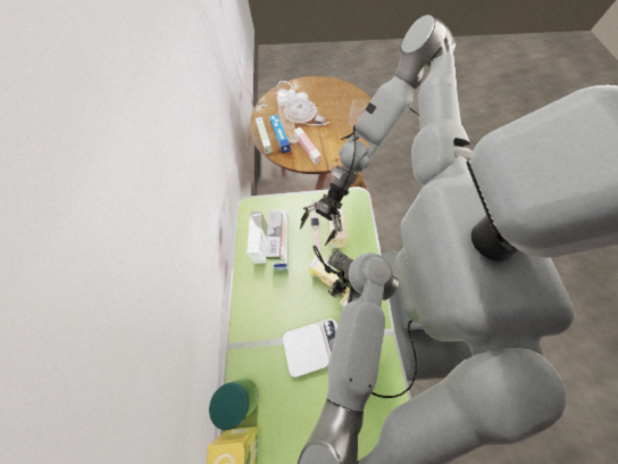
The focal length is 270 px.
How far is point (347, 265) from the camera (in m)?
0.66
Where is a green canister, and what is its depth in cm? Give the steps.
Location: (220, 412)
Edge pixels: (209, 406), (248, 406)
Size in pixels = 248 - 209 = 39 px
Physical size ≈ 10.8 cm
Depth = focal length × physical size / size in pixels = 270 × 10.8 / 39 = 74.8 cm
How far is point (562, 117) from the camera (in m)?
0.27
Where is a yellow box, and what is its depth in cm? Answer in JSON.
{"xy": [241, 444], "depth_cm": 69.1}
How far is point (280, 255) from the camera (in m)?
0.95
